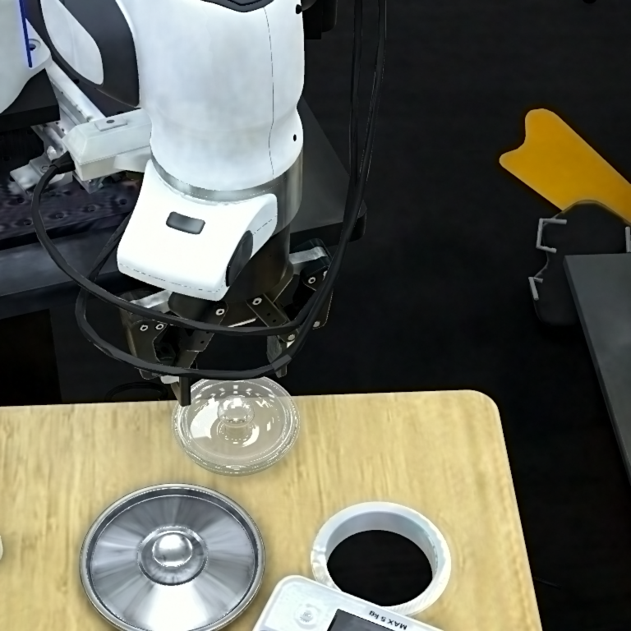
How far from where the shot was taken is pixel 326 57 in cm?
255.7

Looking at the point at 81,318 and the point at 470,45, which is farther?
the point at 470,45

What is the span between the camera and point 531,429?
80.23 inches

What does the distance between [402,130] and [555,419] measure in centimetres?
60.9

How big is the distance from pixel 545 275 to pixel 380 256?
0.241 meters

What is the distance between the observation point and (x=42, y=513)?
3.373ft

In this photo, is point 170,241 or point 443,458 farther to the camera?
point 443,458

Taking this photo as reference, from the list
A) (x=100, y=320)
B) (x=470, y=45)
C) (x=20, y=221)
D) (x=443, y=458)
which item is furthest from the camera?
(x=470, y=45)

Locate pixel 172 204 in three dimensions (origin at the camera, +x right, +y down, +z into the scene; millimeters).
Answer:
(-81, -63, 863)

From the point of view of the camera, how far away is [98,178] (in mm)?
1223

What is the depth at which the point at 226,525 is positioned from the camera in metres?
1.019

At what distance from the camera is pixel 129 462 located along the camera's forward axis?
105.9 cm

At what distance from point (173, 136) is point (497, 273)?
1432 mm

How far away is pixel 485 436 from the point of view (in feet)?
3.563

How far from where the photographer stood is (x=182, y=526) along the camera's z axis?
1012 millimetres

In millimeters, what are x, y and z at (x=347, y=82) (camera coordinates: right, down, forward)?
(52, -381, 2513)

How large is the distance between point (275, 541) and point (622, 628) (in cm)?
93.4
